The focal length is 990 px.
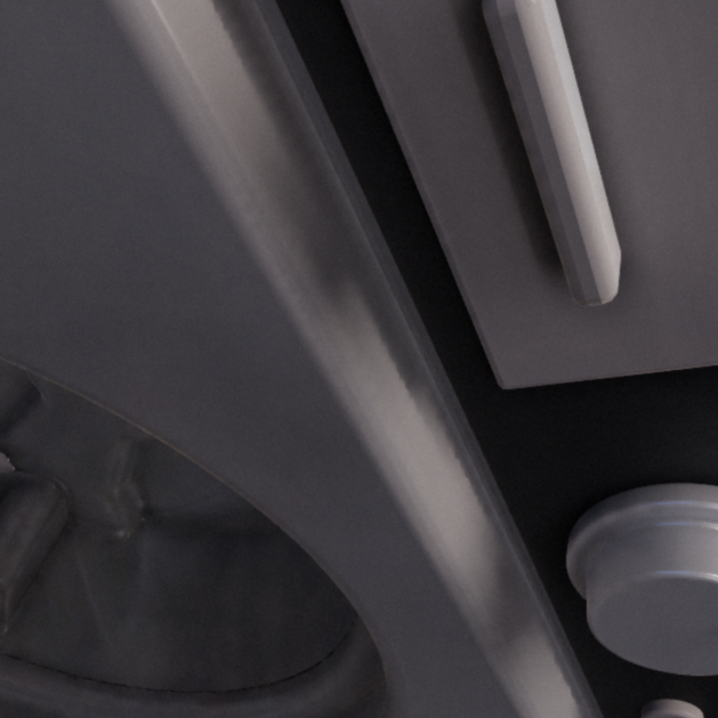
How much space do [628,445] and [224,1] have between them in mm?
108

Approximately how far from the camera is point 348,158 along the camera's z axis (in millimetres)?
160

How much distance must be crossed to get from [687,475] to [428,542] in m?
0.054

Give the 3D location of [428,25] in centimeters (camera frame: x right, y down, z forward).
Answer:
(0.9, -4.4, 13.7)

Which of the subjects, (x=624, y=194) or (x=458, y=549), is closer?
(x=624, y=194)

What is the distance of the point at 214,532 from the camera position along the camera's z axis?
0.435 metres

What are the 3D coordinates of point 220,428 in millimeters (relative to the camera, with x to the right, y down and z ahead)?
(-27, 14, 192)

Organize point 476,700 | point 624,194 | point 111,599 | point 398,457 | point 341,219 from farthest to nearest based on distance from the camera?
point 111,599 → point 476,700 → point 398,457 → point 341,219 → point 624,194

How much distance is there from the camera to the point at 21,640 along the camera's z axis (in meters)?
0.400

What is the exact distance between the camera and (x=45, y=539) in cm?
41.4

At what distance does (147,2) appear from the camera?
0.134m

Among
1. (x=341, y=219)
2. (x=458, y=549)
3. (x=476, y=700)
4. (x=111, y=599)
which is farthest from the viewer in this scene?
(x=111, y=599)

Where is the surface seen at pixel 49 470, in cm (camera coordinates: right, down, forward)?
(-12.9, 4.7, 41.1)

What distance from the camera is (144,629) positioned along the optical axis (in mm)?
407

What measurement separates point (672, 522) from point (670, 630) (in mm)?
24

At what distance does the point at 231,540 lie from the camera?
1.408ft

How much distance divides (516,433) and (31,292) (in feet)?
0.311

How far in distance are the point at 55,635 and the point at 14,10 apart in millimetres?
322

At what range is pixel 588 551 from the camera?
0.207 metres

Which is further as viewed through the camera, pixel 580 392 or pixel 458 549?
pixel 458 549

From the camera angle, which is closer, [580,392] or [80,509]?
[580,392]

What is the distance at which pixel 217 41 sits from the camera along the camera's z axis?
0.144 meters

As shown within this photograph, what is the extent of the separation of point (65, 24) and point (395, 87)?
0.149 feet
